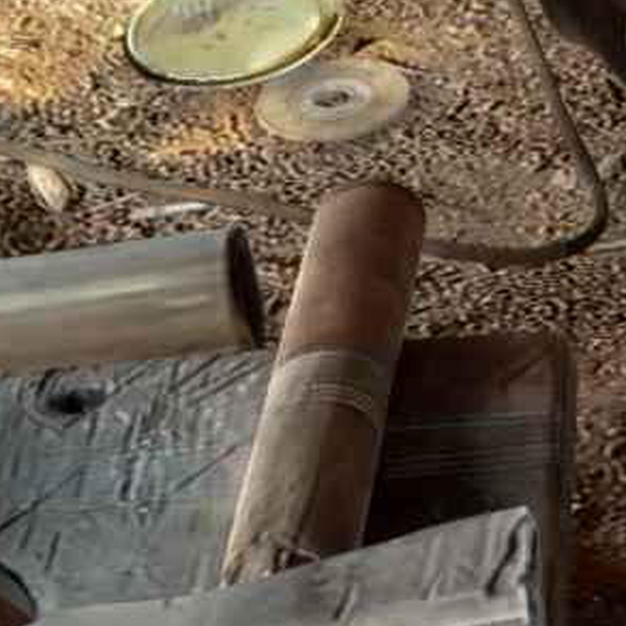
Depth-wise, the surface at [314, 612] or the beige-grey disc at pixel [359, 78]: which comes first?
the surface at [314, 612]
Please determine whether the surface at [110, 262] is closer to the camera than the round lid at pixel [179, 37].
yep
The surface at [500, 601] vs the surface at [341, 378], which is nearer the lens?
the surface at [500, 601]
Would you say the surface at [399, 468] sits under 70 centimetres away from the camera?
nope
